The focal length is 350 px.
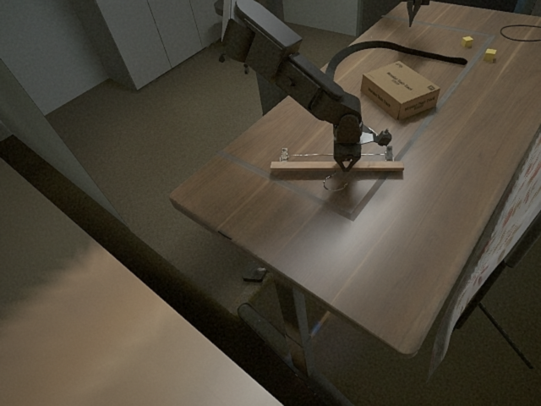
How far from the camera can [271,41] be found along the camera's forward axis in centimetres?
76.1

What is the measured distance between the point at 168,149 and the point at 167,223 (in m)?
0.70

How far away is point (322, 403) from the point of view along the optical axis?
1384mm

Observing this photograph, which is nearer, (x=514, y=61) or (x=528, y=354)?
(x=514, y=61)

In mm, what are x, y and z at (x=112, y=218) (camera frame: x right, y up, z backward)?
(-969, -96, -2173)

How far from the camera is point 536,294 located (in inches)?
61.01

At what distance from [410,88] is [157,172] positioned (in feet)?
5.83

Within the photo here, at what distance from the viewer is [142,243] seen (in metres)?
2.02

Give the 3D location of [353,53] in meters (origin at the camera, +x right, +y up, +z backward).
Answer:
(0.326, 0.585, -1.386)

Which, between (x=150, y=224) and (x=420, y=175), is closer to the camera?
(x=420, y=175)

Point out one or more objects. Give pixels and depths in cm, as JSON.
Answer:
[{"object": "wooden hanger", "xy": [275, 165], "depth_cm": 99.1}, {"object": "belt", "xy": [371, 43], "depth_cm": 138.5}, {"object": "floral cloth backdrop", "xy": [519, 201], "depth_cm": 67.3}, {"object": "brown cardboard box", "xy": [402, 86], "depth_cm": 109.5}]

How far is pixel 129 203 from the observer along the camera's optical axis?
7.348 ft

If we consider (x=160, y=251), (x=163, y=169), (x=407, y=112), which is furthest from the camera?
(x=163, y=169)

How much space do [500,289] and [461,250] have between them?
1.05m

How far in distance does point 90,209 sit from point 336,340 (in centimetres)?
169.7

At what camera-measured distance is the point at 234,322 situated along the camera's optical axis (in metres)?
1.64

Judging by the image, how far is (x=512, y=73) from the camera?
117.3 cm

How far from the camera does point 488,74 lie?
3.885ft
